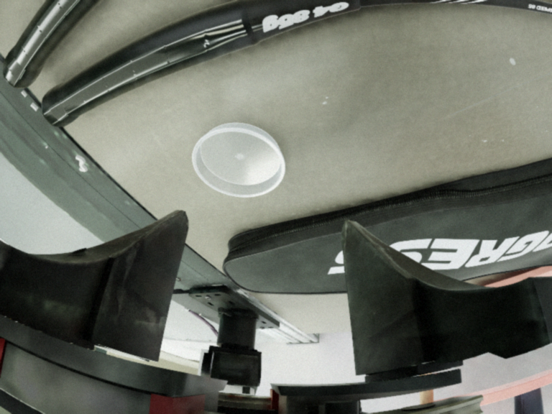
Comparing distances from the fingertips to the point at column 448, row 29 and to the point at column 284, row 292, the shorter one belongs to the point at column 448, row 29.
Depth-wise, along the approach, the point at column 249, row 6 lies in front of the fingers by five centimetres.
